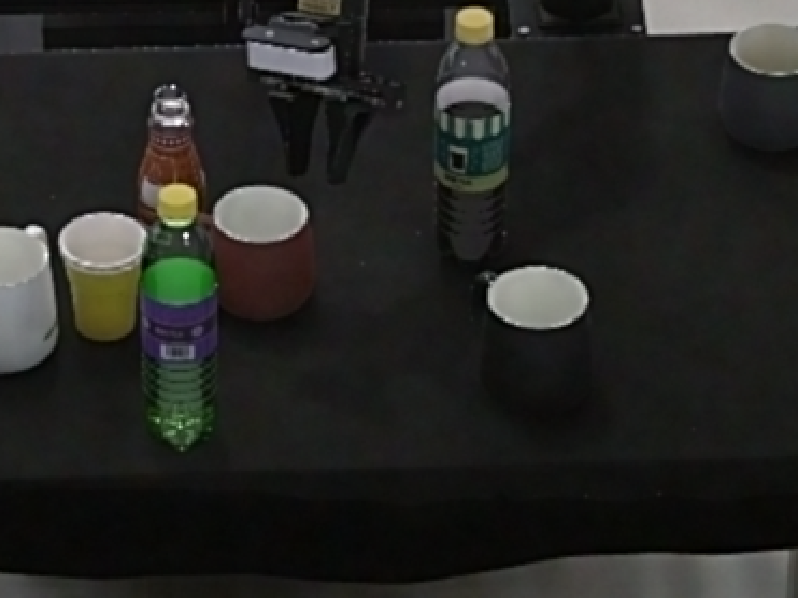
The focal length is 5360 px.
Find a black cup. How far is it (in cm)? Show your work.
Pixel: (519, 343)
Opposite edges: (525, 269), (540, 414)
Size in the image = √((540 - 525)² + (414 - 269)²) = 146 px
Actual size ≈ 12.2 cm
Depth = focal length × actual size / size in the image = 5360 × 12.2 / 146 = 447.9 cm
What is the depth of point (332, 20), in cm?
443.4
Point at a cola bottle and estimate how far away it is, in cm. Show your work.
Pixel: (469, 203)
Opposite edges: (435, 147), (507, 147)
Size in the image = 507 - 435 = 72 px
Actual size ≈ 6.1 cm
Depth = focal length × actual size / size in the image = 5360 × 6.1 / 72 = 454.1 cm
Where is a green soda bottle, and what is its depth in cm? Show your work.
Pixel: (166, 291)
Opposite edges: (142, 330), (216, 330)
Size in the image = 216 - 142 = 74 px
Actual size ≈ 6.0 cm
Depth = focal length × actual size / size in the image = 5360 × 6.0 / 74 = 434.6 cm
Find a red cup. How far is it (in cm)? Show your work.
Pixel: (261, 285)
Opposite edges: (245, 189), (278, 318)
Size in the image = √((278 - 245)² + (318 - 189)²) = 133 px
Actual size ≈ 11.3 cm
Depth = focal length × actual size / size in the image = 5360 × 11.3 / 133 = 455.4 cm
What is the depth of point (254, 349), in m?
4.502
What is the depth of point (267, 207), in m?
4.557
